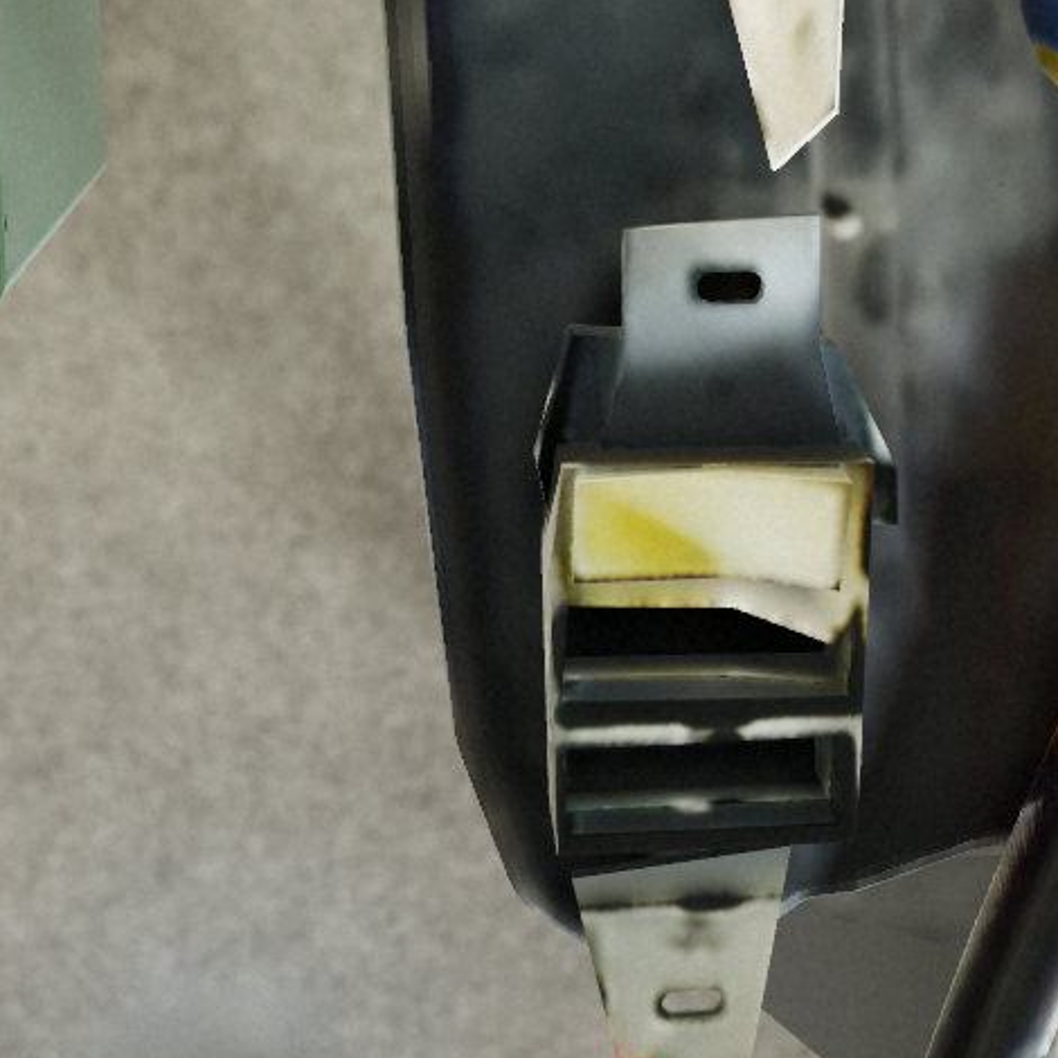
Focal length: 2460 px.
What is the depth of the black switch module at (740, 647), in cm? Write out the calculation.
Actual size ≈ 3.3 cm
Edge pixels: (545, 655), (866, 642)
Size in pixels = √((866 − 545)² + (655 − 642)²) = 321 px
Depth = focal length × actual size ÷ size in pixels = 2460 × 3.3 ÷ 321 = 25.3 cm
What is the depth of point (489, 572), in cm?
26.0
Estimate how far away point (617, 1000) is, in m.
0.269
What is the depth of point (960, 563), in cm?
26.8
